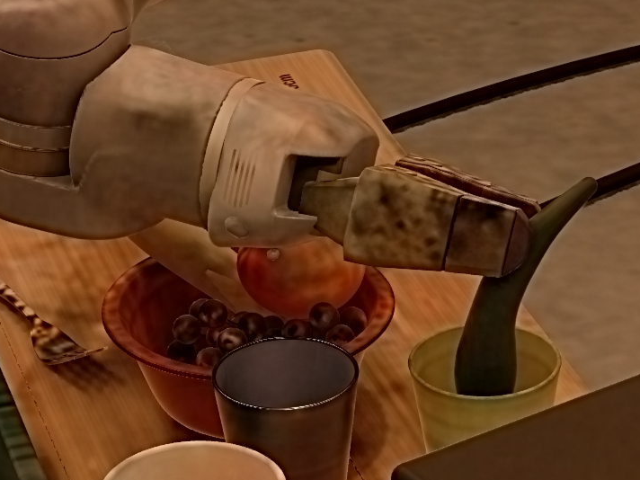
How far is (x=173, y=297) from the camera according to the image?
177.9 cm

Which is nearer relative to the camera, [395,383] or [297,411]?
[297,411]

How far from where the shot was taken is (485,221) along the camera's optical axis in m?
1.54

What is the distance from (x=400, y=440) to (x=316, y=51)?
538mm

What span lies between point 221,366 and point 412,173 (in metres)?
0.14

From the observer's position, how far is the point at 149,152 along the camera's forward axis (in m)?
1.58

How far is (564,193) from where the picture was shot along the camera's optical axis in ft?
5.11

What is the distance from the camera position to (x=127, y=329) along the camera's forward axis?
171.7cm

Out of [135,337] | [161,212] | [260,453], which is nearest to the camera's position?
[260,453]

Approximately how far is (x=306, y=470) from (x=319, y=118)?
0.18m

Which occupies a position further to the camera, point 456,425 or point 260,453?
point 456,425

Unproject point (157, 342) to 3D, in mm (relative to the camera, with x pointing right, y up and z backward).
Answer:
(-93, -59, -1766)

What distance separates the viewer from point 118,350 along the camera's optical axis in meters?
1.82

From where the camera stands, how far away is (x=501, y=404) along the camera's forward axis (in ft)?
5.22

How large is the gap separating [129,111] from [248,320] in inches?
7.20

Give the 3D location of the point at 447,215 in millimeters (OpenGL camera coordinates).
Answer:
(64, 12, -1543)

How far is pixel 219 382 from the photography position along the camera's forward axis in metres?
1.59
